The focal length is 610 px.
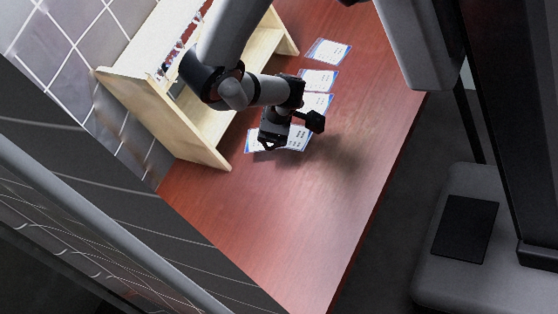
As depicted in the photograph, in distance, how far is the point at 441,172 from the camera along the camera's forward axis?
6.955 feet

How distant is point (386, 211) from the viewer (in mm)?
2125

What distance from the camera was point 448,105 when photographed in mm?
2267

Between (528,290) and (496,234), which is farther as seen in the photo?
(496,234)

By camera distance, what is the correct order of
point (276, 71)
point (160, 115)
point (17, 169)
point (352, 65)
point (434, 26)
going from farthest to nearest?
1. point (276, 71)
2. point (352, 65)
3. point (160, 115)
4. point (434, 26)
5. point (17, 169)

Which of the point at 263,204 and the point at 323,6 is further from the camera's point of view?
the point at 323,6

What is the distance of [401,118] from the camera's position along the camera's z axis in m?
1.375

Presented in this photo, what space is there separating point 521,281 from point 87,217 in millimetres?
1354

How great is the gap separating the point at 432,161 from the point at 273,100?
119.1 centimetres

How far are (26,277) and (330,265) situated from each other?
4.483ft

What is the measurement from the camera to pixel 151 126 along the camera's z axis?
1486 millimetres

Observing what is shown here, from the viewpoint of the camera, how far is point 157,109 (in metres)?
1.361

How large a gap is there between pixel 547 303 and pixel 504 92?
0.728 meters

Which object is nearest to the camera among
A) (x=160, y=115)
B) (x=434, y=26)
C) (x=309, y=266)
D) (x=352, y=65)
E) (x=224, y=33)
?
(x=224, y=33)

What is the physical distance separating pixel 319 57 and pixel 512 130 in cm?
58.7

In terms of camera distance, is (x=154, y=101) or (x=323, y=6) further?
(x=323, y=6)

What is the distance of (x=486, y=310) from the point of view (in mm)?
1606

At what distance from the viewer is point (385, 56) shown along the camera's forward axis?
4.932ft

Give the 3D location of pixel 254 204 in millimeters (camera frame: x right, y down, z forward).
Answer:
(-58, 111, 1416)

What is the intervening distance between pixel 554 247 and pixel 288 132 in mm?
745

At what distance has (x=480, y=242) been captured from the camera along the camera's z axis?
1.702 m

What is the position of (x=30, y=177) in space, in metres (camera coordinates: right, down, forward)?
(-0.206, 0.017, 0.504)

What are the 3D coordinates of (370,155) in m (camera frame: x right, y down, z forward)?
(0.205, -0.003, 1.353)
